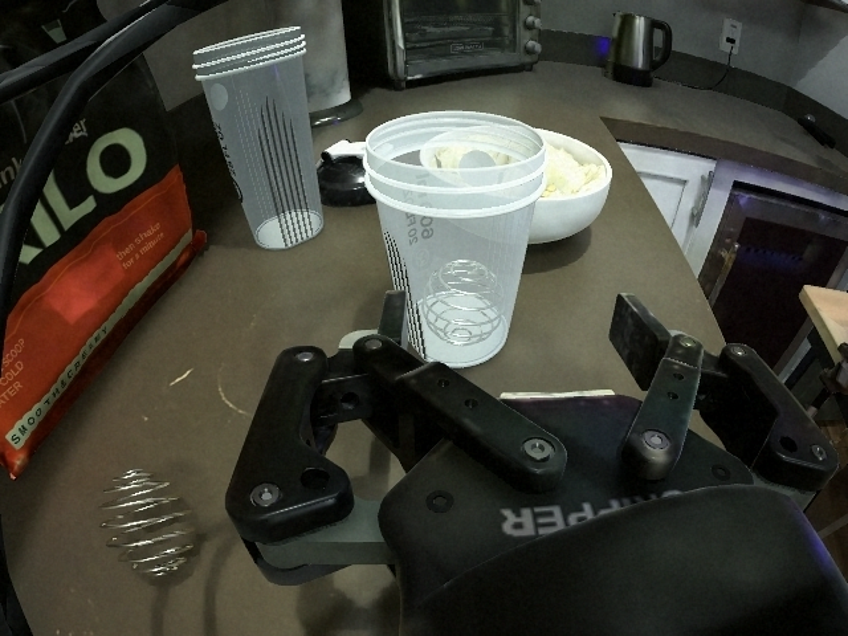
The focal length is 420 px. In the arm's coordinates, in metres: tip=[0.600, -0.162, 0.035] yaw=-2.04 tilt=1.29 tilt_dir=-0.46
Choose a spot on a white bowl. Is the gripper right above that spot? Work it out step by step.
White bowl: pixel (555, 217)
Spot straight below the gripper: (492, 415)
Offset right in the image ~ 0.055 m
Offset up in the image ~ 0.124 m
Image right, in the arm's axes = (cos(yaw), sin(yaw)) = (cos(-2.04), sin(-2.04)) = (-0.452, -0.892)
Image up, in the arm's axes = (-sin(yaw), cos(yaw)) = (0.892, -0.452)
Move = offset right * image right + offset up * image up = 0.055 * (-0.452, -0.892) + 0.124 * (0.892, -0.452) = (0.086, -0.105) m
New position = tip + move = (0.600, -0.162) + (0.086, -0.105) = (0.686, -0.267) m
Length of the move = sqrt(0.086**2 + (-0.105)**2) = 0.136 m
Lined up (within 0.02 m)? 0.136 >= 0.02, so no
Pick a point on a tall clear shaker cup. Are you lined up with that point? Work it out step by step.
Tall clear shaker cup: pixel (253, 113)
Spot straight below the gripper: (492, 415)
Offset right in the image ~ -0.161 m
Offset up in the image ~ 0.167 m
Image right, in the arm's axes = (cos(yaw), sin(yaw)) = (cos(-2.04), sin(-2.04)) = (-0.452, -0.892)
Image up, in the arm's axes = (-sin(yaw), cos(yaw)) = (0.892, -0.452)
Move = offset right * image right + offset up * image up = -0.161 * (-0.452, -0.892) + 0.167 * (0.892, -0.452) = (0.222, 0.068) m
New position = tip + move = (0.600, -0.162) + (0.222, 0.068) = (0.822, -0.094) m
Length of the move = sqrt(0.222**2 + 0.068**2) = 0.232 m
Lined up (within 0.02 m)? 0.232 >= 0.02, so no
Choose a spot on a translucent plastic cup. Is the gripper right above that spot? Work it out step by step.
Translucent plastic cup: pixel (464, 198)
Spot straight below the gripper: (492, 415)
Offset right in the image ~ -0.018 m
Offset up in the image ~ 0.026 m
Image right, in the arm's axes = (cos(yaw), sin(yaw)) = (cos(-2.04), sin(-2.04)) = (-0.452, -0.892)
Image up, in the arm's axes = (-sin(yaw), cos(yaw)) = (0.892, -0.452)
Move = offset right * image right + offset up * image up = -0.018 * (-0.452, -0.892) + 0.026 * (0.892, -0.452) = (0.031, 0.004) m
New position = tip + move = (0.600, -0.162) + (0.031, 0.004) = (0.631, -0.158) m
Length of the move = sqrt(0.031**2 + 0.004**2) = 0.031 m
Lined up (within 0.02 m)? 0.031 >= 0.02, so no
